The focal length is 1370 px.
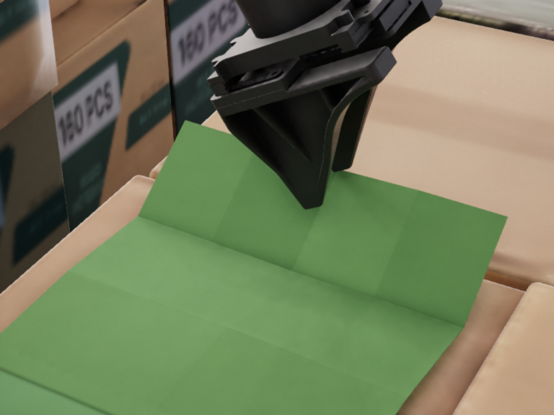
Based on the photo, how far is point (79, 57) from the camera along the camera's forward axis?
5.571 ft

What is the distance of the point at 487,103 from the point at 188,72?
1.093 meters

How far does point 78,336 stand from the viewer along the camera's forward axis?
0.708 m

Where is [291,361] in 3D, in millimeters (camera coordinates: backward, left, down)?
(-684, -7, 77)

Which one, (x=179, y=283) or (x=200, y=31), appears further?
(x=200, y=31)

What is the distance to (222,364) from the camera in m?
0.684

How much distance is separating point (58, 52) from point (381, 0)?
1088 mm

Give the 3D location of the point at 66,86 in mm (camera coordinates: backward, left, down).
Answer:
(-1688, 260, -149)

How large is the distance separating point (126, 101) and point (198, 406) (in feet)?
3.927

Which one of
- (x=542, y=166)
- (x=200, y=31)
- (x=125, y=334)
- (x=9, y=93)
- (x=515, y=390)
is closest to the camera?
(x=515, y=390)

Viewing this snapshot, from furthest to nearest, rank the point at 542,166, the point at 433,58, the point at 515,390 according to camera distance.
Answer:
the point at 433,58 → the point at 542,166 → the point at 515,390

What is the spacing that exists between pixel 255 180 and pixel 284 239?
0.041m

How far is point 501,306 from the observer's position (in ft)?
2.381

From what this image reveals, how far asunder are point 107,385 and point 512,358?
0.202 meters

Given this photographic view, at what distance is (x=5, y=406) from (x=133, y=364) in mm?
66

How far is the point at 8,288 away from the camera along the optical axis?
29.39 inches

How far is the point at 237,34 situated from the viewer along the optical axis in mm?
2060

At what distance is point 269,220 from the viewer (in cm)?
77.0

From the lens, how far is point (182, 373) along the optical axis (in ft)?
2.231

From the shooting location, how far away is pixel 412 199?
744 mm

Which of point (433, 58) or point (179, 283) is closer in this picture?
point (179, 283)

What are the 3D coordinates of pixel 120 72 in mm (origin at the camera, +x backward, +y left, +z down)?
(-1791, 205, -177)

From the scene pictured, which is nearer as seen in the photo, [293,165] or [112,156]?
[293,165]
